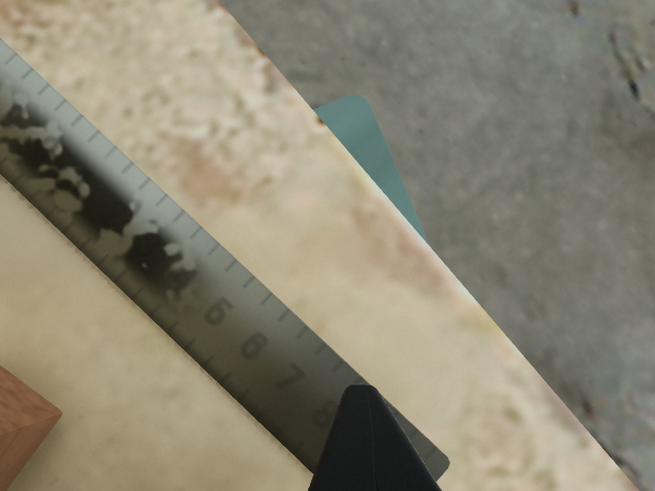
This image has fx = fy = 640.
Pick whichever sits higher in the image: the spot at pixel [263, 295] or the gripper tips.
The spot at pixel [263, 295]

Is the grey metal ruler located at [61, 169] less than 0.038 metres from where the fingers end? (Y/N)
N

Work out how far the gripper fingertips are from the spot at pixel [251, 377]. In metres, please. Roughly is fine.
0.03 metres

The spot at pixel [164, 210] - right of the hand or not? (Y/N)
N

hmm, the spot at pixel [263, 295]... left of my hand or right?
Left

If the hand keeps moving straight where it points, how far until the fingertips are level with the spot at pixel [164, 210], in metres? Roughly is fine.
0.04 metres

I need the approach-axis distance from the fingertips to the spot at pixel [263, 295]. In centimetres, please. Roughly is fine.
3 centimetres

